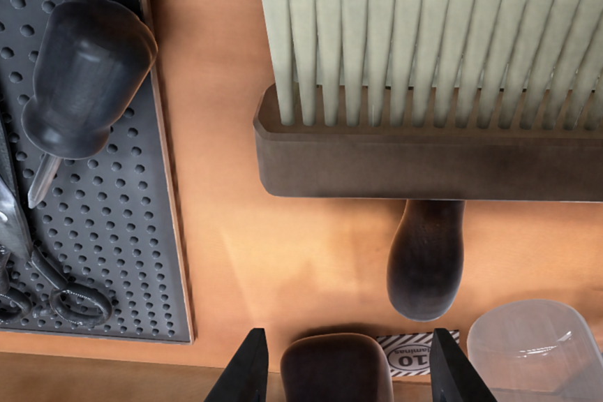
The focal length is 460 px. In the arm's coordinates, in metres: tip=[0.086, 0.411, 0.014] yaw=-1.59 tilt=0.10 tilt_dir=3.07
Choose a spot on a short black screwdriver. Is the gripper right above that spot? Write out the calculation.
Short black screwdriver: pixel (77, 42)
Where the gripper would land: (348, 178)
Gap right in the image ≈ -0.065 m
Gap up in the image ≈ 0.066 m
Image right, in the arm's axes = (cos(yaw), sin(yaw)) = (cos(-1.59), sin(-1.59)) = (-0.019, -1.000)
Image up, in the arm's axes = (-sin(yaw), cos(yaw)) = (1.000, -0.019)
Move = gap right × image right + gap up × image up = -0.065 × (-0.019, -1.000) + 0.066 × (1.000, -0.019) = (0.067, 0.064) m
Goal = tip + move = (0.086, 0.411) + (0.067, 0.064) = (0.153, 0.475) m
Length of the move = √(0.067² + 0.064²) = 0.093 m
Lined up (within 0.02 m)? 0.093 ≥ 0.02, so no
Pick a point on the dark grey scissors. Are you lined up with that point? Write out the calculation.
Dark grey scissors: pixel (8, 218)
Where the gripper would land: (348, 178)
Gap right in the image ≈ -0.128 m
Gap up in the image ≈ -0.009 m
Image right, in the arm's axes = (cos(yaw), sin(yaw)) = (cos(-1.59), sin(-1.59)) = (-0.019, -1.000)
Image up, in the arm's axes = (-sin(yaw), cos(yaw)) = (1.000, -0.019)
Move = gap right × image right + gap up × image up = -0.128 × (-0.019, -1.000) + (-0.009) × (1.000, -0.019) = (-0.007, 0.128) m
Goal = tip + move = (0.086, 0.411) + (-0.007, 0.128) = (0.079, 0.539) m
Length of the move = √((-0.007)² + 0.128²) = 0.128 m
Lined up (within 0.02 m)? 0.128 ≥ 0.02, so no
